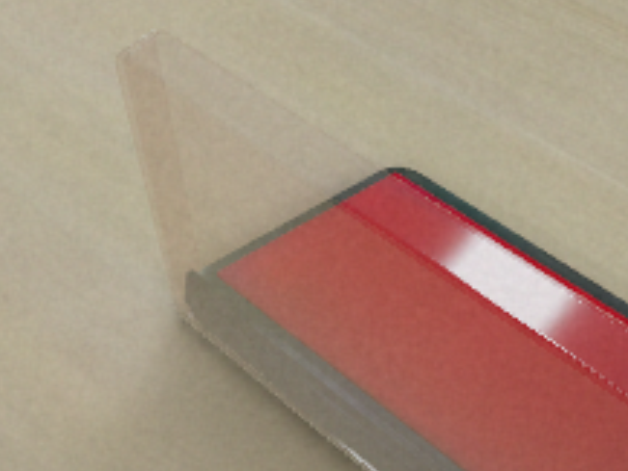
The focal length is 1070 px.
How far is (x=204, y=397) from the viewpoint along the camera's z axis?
0.239 meters

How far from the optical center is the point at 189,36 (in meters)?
0.363

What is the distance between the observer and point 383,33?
1.255 feet

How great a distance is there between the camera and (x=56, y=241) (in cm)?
27.3

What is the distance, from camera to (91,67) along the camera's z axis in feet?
1.111

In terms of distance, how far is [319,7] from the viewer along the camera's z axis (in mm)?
391

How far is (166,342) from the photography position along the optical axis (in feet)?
0.823

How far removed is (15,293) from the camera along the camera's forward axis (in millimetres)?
256
